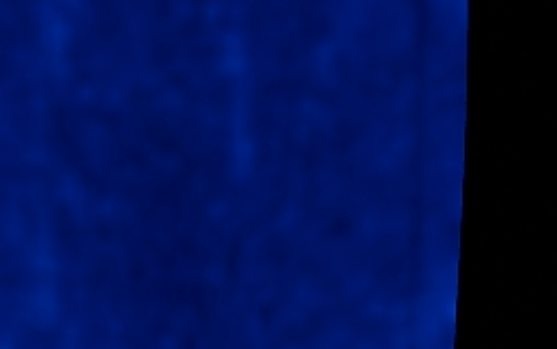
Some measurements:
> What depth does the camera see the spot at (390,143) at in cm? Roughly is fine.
Roughly 12 centimetres from the viewpoint.
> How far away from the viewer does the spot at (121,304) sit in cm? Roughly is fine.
The spot at (121,304) sits about 12 centimetres away.
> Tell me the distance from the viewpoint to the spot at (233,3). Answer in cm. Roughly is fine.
12 centimetres.
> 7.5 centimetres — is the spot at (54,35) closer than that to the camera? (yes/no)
No
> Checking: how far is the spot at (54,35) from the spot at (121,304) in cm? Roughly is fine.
roughly 3 centimetres
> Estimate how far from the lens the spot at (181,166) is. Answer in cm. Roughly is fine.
Maybe 12 centimetres.
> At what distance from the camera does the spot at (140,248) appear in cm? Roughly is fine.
12 centimetres or so.
